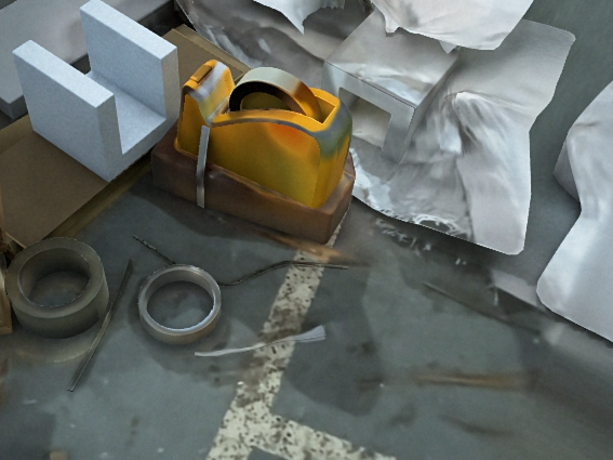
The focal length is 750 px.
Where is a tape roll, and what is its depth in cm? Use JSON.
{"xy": [290, 95], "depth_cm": 78.6}
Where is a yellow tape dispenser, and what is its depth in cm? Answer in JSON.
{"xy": [310, 170], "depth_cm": 82.6}
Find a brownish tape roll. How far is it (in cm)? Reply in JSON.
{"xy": [36, 254], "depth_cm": 82.0}
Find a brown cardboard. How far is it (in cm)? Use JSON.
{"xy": [28, 169], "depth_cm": 89.2}
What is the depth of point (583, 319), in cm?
89.0
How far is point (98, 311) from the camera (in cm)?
82.4
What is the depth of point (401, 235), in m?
0.944
